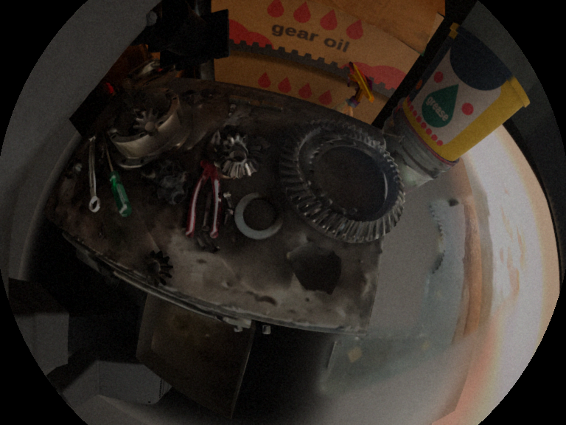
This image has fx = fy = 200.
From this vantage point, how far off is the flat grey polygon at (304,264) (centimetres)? 31.8cm
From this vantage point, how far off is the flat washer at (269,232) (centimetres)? 32.8cm
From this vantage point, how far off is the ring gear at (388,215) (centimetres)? 34.6cm
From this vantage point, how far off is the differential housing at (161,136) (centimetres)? 30.6cm
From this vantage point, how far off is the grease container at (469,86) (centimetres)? 31.0cm
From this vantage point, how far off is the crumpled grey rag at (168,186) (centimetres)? 30.2cm
